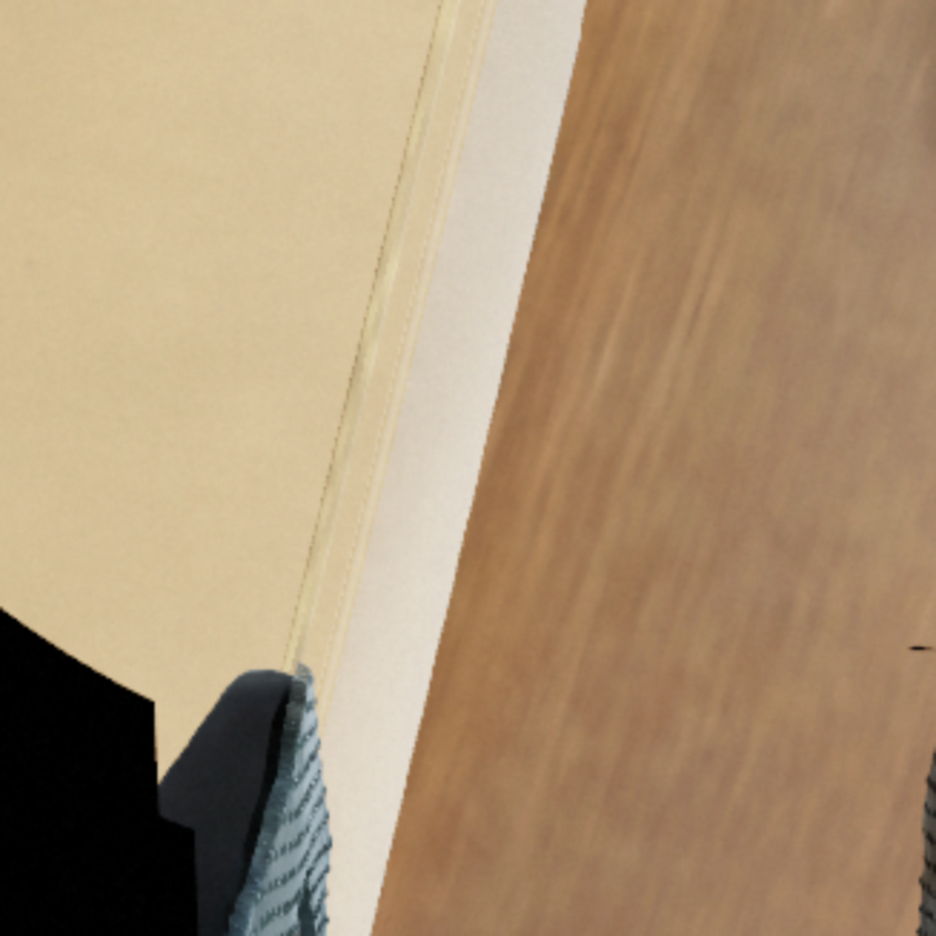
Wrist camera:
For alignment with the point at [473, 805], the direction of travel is left.
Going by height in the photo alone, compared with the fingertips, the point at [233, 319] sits higher.
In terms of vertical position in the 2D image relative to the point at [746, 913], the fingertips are further up.
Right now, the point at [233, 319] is 53 millimetres from the gripper tips.
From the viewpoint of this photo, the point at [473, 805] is 252 millimetres away.
